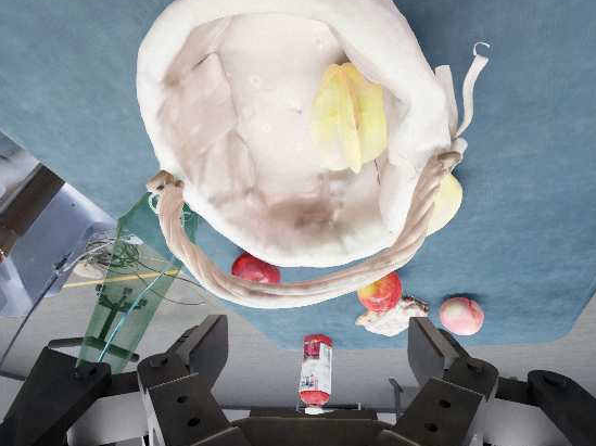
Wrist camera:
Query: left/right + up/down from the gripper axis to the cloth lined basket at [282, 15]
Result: Left by 2.8 centimeters, then up by 18.9 centimeters
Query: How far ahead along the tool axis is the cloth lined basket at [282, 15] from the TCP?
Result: 11.3 centimeters
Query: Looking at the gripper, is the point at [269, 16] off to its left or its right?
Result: Left
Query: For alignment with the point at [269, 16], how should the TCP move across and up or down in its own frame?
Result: Left by 3.7 centimeters, then up by 18.9 centimeters
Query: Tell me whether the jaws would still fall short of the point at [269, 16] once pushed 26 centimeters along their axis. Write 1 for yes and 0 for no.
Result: 0
